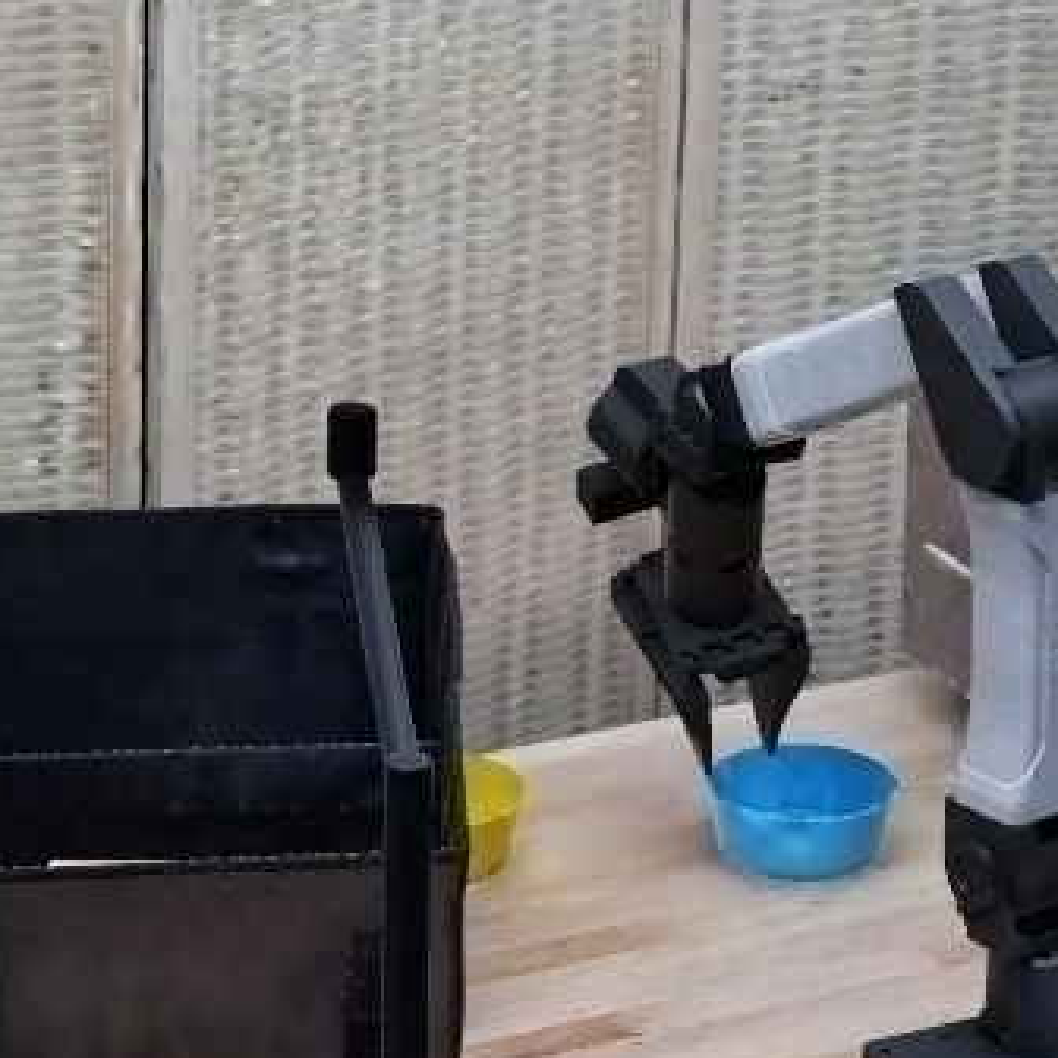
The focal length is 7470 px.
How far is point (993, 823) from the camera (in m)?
4.21
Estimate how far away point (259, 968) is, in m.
4.07
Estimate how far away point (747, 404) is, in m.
4.28
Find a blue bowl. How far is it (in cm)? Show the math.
Location: (788, 804)
Edges: (715, 812), (891, 812)
Apparent span = 891 − 715 = 176 px
True span ≈ 10.6 cm
Depth = focal length × true span ÷ apparent span = 7470 × 10.6 ÷ 176 = 449.9 cm
